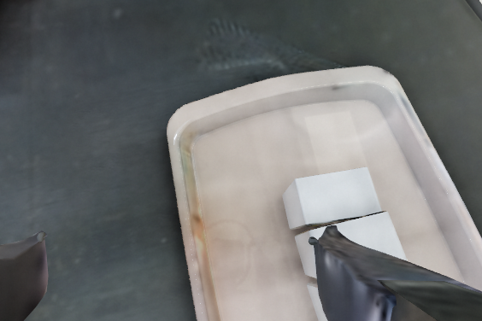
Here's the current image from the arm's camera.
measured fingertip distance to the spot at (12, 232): 0.15 meters.
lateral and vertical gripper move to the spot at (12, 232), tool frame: 0.11 meters left / 0.05 meters down.
